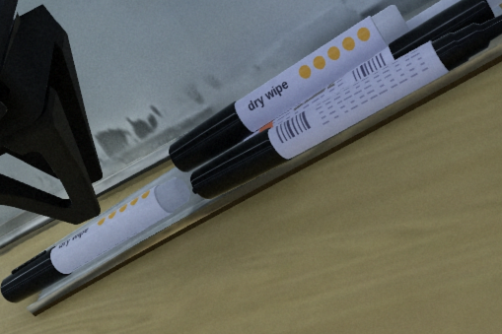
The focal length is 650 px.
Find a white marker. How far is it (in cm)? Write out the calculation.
Pixel: (165, 193)
Opposite edges: (112, 212), (128, 238)
Span in pixels = √((128 - 112)² + (238 - 212)²) = 31 px
Physical span ≈ 1.6 cm
Distance = focal length · physical span / span in pixels = 650 · 1.6 / 31 = 33.5 cm
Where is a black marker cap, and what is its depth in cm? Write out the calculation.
Pixel: (32, 278)
Opposite edges: (24, 263), (41, 291)
Span in pixels = √((41 - 24)² + (291 - 263)²) = 33 px
Physical span ≈ 1.8 cm
Distance = focal length · physical span / span in pixels = 650 · 1.8 / 33 = 35.5 cm
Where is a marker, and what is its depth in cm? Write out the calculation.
Pixel: (337, 105)
Opposite edges: (390, 63), (407, 94)
Span in pixels = √((407 - 390)² + (94 - 63)²) = 35 px
Physical span ≈ 1.5 cm
Distance = focal length · physical span / span in pixels = 650 · 1.5 / 35 = 27.9 cm
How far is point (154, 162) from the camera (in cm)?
42.0
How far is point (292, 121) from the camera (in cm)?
28.3
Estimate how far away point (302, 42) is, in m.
0.352
